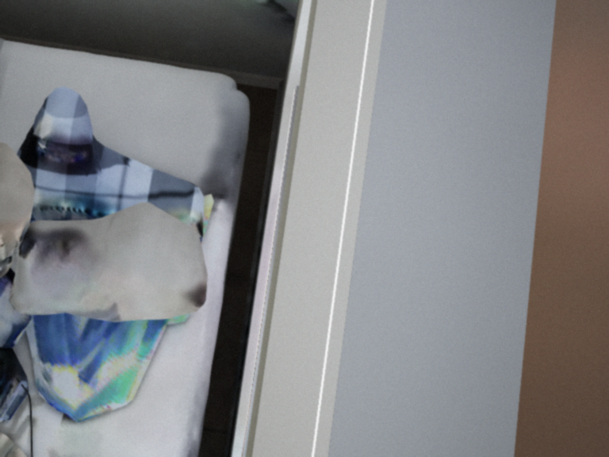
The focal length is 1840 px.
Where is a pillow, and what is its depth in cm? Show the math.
Location: (112, 276)
Opposite edges: (15, 269), (203, 257)
Span in the image = √((203 - 15)² + (269 - 257)²) = 188 px
Real span ≈ 44.3 cm
Depth = focal length × real span / span in the image = 1840 × 44.3 / 188 = 433.6 cm
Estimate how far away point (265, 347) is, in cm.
280.9
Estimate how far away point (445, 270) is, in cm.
314.3
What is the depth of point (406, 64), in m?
3.268
